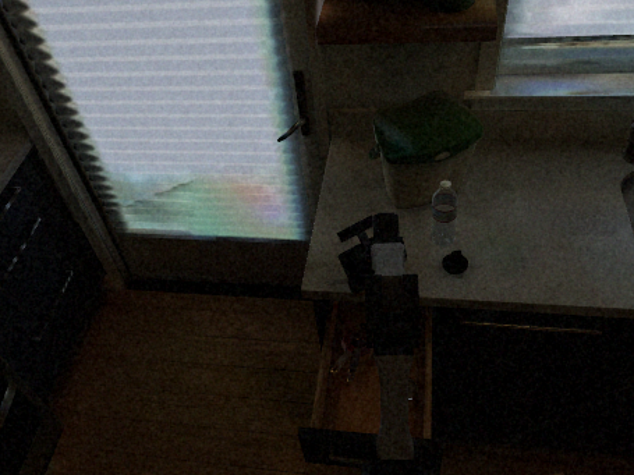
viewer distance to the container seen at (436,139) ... 151 centimetres
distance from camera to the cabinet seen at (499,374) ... 168 centimetres
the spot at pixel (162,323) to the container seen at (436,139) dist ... 161 centimetres
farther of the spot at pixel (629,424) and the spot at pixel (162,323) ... The spot at pixel (162,323)
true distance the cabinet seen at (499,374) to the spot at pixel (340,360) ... 52 centimetres
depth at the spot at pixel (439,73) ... 172 centimetres
